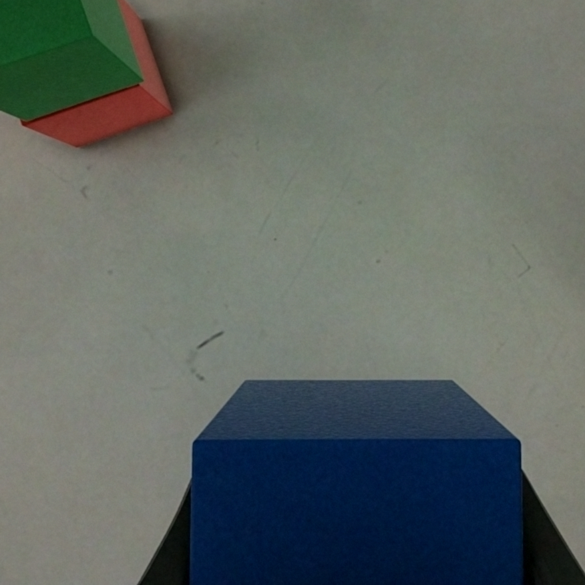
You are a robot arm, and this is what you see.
**The red cube at pixel (130,101): how far in front of the fingers, along the direction the hand points? Round it.**
About 7 inches.

**What's the sideways correction so the jaws line up with the red cube at pixel (130,101)? Round it.**
That's 4 inches to the left.

